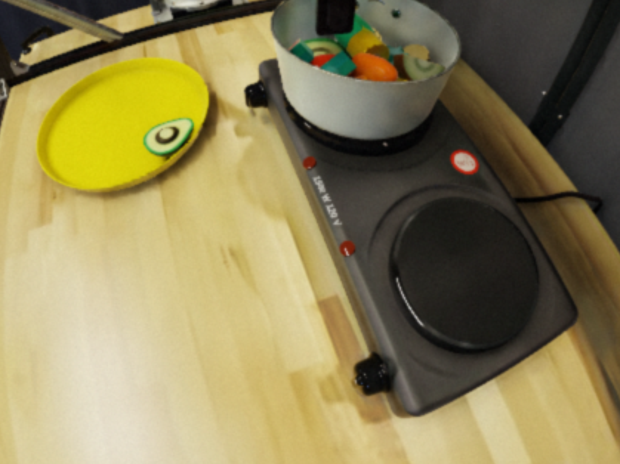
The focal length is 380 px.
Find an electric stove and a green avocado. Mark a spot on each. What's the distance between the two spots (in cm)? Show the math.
Electric stove: at (407, 244), depth ≈ 28.8 cm
Green avocado: at (172, 139), depth ≈ 43.3 cm
Gap in the image plane ≈ 24.1 cm
Depth gap = 43.3 - 28.8 = 14.5 cm
Straight-line distance = √(gap in the image plane² + depth gap²) = √(24.1² + 14.5²) = 28.1 cm
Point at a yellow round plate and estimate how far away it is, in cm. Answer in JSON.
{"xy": [119, 117], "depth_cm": 50.4}
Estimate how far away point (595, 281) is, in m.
0.314
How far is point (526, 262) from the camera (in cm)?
26.7
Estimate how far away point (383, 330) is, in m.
0.262
